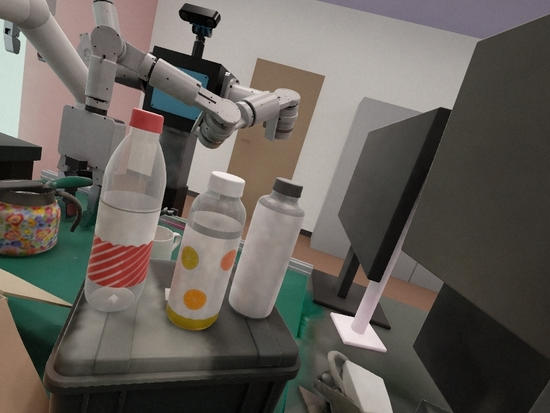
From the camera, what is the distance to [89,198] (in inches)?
26.74

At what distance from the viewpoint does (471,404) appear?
33.4 cm

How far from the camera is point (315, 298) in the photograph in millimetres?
724

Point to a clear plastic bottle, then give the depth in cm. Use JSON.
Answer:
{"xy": [126, 224], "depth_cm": 27.8}

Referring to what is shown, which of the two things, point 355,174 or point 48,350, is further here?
point 355,174

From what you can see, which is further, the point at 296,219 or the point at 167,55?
the point at 167,55

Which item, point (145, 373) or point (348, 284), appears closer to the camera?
point (145, 373)

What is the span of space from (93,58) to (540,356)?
2.892 ft

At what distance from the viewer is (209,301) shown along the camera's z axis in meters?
0.314

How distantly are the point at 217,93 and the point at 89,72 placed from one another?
54.2 centimetres

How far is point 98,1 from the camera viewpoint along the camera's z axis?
1156 mm

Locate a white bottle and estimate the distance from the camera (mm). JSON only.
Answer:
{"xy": [247, 291], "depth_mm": 364}

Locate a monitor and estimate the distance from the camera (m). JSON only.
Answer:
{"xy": [389, 194], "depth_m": 0.548}

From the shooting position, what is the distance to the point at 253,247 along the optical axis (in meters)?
0.357

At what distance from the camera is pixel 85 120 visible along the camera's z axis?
64.8cm

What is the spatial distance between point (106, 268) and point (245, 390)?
0.212m

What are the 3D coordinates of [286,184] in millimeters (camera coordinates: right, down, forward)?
(14, -27, 346)

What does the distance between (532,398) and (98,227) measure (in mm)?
454

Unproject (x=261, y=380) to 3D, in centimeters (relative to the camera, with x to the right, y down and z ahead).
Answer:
(-1.6, 20.2, 32.5)

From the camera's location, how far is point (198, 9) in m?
1.043

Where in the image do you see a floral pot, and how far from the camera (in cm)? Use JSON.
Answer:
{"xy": [12, 230], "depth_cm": 50.4}
